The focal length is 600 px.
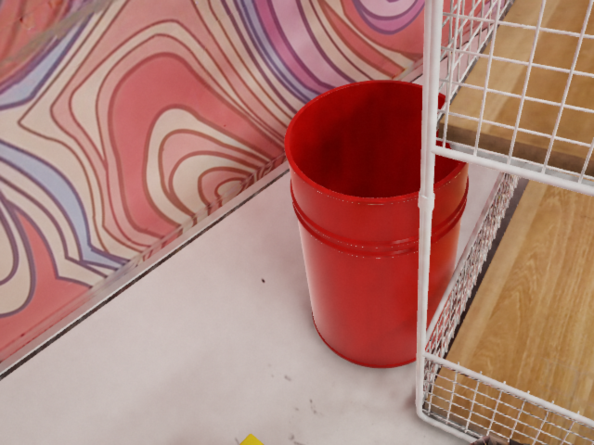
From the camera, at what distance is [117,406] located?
435 millimetres

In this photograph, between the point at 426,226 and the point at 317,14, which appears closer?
the point at 426,226

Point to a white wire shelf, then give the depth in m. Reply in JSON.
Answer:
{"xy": [524, 68], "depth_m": 0.247}

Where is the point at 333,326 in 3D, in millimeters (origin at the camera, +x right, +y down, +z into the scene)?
(25, 72, 416)

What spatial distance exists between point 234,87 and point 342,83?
0.492 feet

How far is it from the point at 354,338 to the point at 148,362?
0.528 feet

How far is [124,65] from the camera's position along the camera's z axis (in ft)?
1.51

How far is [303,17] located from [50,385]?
386mm

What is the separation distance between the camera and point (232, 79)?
21.21 inches

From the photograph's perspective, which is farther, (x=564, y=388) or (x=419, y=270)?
(x=564, y=388)

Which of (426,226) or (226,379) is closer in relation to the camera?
(426,226)

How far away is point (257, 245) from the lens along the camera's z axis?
52.4 cm

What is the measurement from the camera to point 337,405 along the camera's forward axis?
41.7 centimetres

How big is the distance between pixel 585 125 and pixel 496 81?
4.1cm

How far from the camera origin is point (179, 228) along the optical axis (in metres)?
0.58

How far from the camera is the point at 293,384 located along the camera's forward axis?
0.43m

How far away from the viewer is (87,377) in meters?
0.45

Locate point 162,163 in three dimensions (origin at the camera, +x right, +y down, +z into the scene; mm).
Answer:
(-117, -52, 527)
